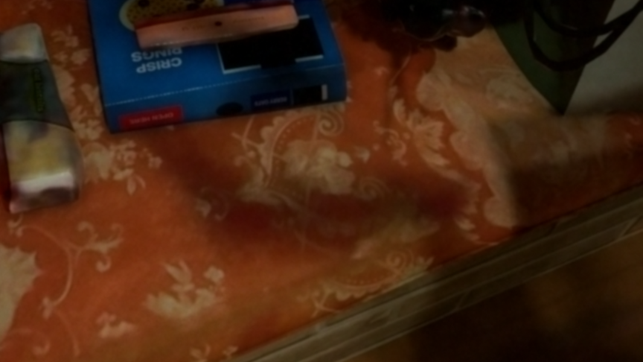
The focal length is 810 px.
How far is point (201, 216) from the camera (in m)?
0.604
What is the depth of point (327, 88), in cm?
65.9
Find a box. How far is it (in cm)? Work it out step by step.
Position in the image: (245, 86)
Edge pixels: (96, 57), (331, 25)
Size in pixels = sqrt((331 - 96)^2 + (57 - 25)^2) = 237 px
Actual size ≈ 19.4 cm
Distance from the camera = focal length * actual size / size in pixels = 810 * 19.4 / 237 = 66.3 cm
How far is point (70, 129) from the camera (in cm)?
58.5
